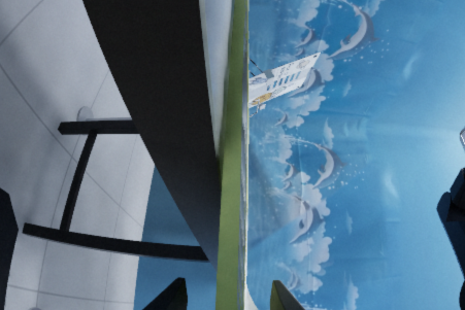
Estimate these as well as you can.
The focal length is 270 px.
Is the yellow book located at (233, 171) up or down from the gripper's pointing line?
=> up
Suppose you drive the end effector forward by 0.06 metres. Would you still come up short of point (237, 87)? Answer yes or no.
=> no
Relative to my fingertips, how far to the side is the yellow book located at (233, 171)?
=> right by 0.002 metres
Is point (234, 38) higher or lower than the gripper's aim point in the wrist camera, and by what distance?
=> up by 0.102 metres
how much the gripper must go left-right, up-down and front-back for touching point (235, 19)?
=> right by 0.002 metres, up by 0.116 metres and forward by 0.074 metres
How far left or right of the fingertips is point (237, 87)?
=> right by 0.003 metres
